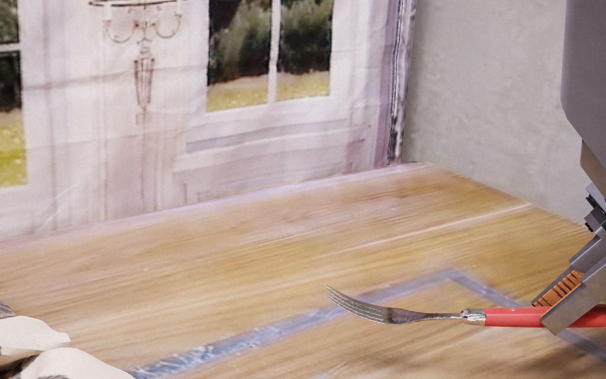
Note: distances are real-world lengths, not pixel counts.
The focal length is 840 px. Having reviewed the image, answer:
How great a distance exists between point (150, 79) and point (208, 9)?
0.092 meters

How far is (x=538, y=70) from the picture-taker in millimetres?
954

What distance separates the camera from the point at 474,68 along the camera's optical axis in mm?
1029

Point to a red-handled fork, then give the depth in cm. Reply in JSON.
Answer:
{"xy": [488, 318], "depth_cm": 57.0}

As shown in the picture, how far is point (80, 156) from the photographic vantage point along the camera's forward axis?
793 millimetres

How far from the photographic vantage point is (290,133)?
95.9 cm

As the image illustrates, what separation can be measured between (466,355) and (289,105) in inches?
15.76

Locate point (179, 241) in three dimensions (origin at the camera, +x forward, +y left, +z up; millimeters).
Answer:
(798, 118, -50)

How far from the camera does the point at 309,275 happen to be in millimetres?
752

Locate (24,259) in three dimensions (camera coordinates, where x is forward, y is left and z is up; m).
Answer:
(0.739, 0.246, -0.061)

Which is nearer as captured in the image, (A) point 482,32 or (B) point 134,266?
(B) point 134,266

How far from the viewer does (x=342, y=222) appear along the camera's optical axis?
0.874 m

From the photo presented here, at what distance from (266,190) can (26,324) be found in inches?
16.13

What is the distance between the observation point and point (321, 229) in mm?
854

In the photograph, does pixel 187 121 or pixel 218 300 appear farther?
pixel 187 121

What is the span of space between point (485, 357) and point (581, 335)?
9.9 centimetres

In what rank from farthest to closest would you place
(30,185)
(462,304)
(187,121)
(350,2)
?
(350,2), (187,121), (30,185), (462,304)

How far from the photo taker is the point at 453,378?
612 millimetres
